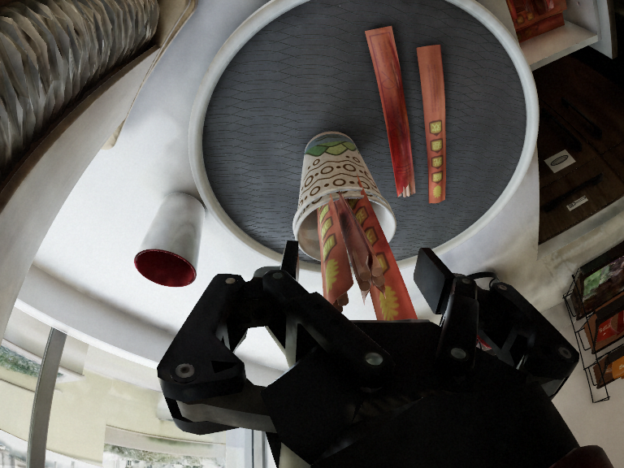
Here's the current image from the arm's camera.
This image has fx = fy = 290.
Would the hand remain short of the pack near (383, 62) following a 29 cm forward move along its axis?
no
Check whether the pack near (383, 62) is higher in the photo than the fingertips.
yes
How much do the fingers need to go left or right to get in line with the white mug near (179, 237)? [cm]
18.8 cm left
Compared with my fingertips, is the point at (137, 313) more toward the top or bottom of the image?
bottom
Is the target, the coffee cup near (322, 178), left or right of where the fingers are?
left
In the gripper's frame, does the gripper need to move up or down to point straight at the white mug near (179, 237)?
down
